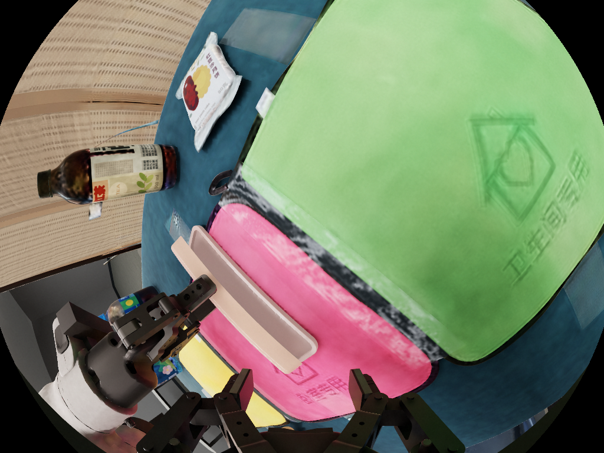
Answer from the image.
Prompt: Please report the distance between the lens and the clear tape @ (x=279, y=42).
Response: 15.2 cm

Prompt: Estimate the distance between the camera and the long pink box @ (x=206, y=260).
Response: 25.8 cm

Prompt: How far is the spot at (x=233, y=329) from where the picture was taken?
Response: 27.3 cm

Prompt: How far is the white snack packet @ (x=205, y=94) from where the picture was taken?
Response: 18.0 cm

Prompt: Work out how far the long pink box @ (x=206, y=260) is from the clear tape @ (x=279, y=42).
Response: 25.8 cm

